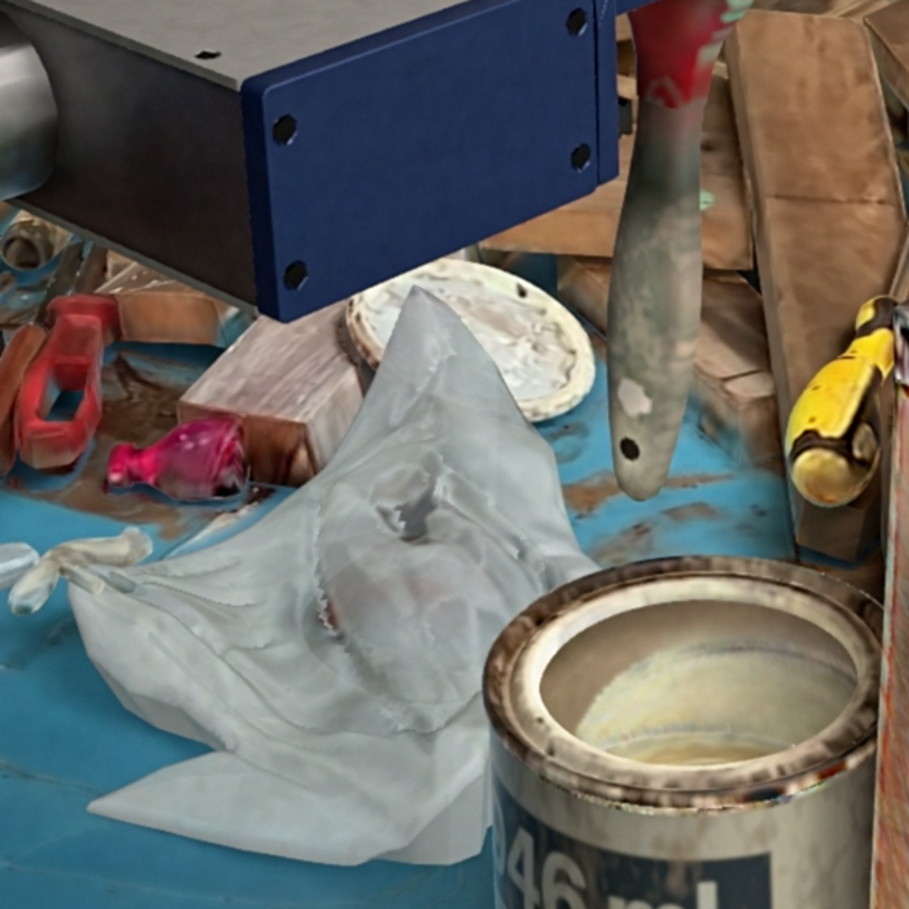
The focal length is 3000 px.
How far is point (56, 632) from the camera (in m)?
0.955
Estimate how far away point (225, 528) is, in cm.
102.4
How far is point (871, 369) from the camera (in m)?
1.010
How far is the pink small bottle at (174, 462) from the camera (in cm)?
101.4
